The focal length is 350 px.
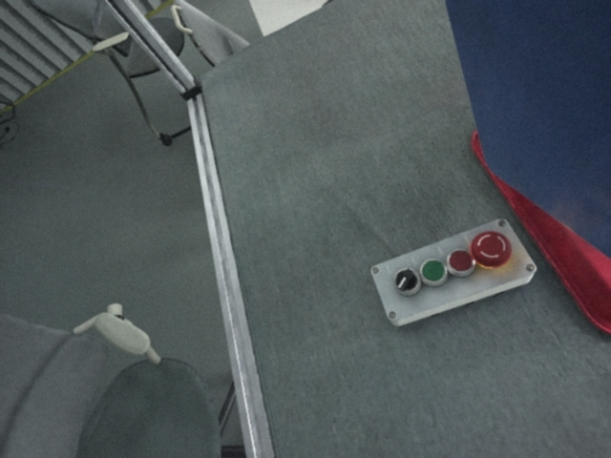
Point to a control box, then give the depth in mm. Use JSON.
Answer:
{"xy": [489, 247], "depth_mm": 356}

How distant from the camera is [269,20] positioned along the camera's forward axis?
41.24 inches

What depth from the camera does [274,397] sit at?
0.464 metres

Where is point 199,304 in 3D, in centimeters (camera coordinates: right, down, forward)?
(-44.3, 31.6, 145.9)

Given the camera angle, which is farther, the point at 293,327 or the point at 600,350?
the point at 293,327

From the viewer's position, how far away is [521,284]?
382 millimetres

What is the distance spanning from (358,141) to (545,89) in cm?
35.2

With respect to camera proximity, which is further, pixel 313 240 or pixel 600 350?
pixel 313 240

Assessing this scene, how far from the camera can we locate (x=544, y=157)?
0.292 metres

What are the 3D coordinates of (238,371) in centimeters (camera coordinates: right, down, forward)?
(-9.7, 20.6, 50.7)

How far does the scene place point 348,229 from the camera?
526mm

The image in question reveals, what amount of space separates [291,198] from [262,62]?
0.372 metres

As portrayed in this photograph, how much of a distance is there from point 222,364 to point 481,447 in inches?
43.36

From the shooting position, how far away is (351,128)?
1.982 ft

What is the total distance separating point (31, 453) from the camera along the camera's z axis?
66.4 centimetres

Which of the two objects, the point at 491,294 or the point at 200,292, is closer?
the point at 491,294

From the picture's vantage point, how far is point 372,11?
70.9 centimetres

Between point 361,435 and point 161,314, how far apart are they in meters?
1.299
